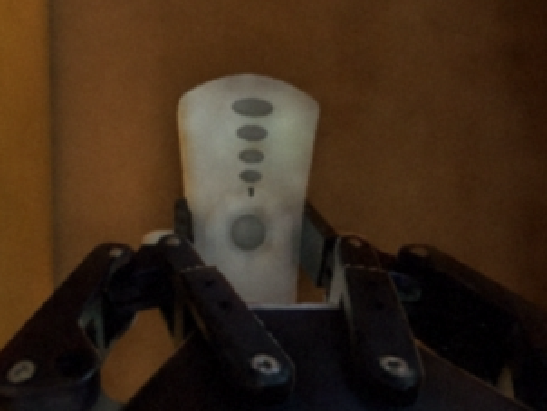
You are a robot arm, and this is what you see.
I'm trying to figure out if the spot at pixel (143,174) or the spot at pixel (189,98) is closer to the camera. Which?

spot at pixel (189,98)

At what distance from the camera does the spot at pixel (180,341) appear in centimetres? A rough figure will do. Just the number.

10

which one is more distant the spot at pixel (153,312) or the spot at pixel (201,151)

spot at pixel (153,312)

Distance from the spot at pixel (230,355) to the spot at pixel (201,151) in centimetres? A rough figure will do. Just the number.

9

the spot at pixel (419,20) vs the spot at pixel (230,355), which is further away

spot at pixel (419,20)

